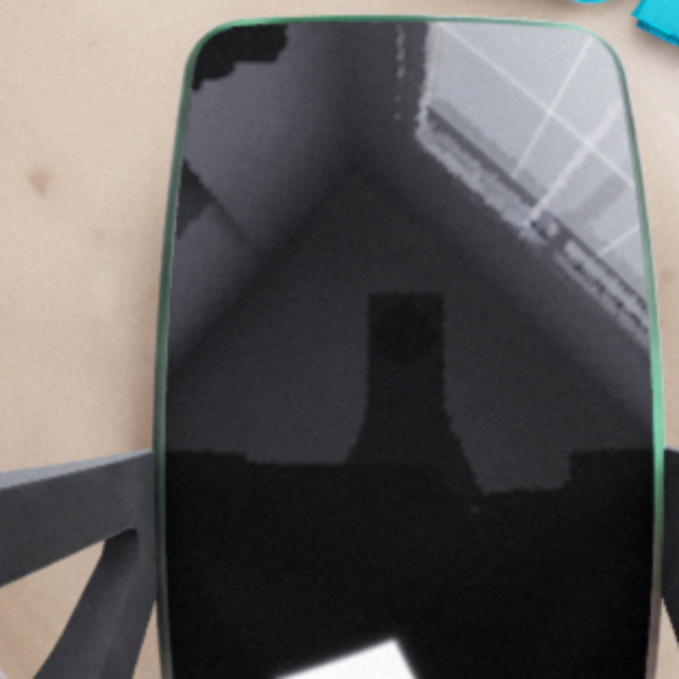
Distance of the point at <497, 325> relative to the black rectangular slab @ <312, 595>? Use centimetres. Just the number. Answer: 4.8
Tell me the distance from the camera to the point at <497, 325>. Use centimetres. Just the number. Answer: 8.8
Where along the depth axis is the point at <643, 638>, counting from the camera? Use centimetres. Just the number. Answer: 8.0
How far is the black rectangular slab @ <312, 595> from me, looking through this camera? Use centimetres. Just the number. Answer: 8.6
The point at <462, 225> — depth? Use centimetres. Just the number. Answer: 9.1
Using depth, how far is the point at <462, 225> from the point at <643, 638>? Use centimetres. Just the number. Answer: 7.1
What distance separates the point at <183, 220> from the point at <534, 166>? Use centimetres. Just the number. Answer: 5.6
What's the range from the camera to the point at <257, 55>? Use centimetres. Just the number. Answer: 9.7
